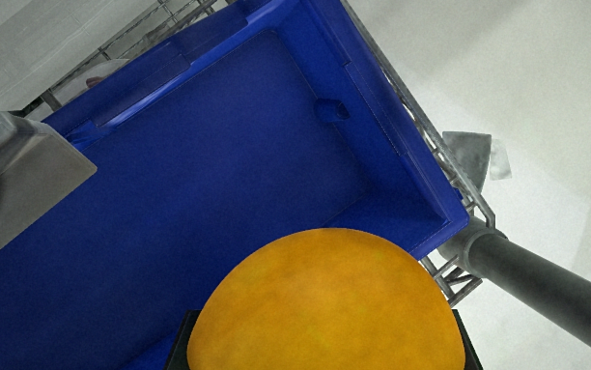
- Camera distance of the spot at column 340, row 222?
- approximately 13.9 inches
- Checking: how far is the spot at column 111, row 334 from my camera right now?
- approximately 13.7 inches
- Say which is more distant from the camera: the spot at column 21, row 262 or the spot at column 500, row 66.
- the spot at column 500, row 66
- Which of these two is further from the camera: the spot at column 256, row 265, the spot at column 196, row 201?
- the spot at column 196, row 201
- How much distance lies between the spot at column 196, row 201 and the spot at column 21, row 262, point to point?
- approximately 3.6 inches
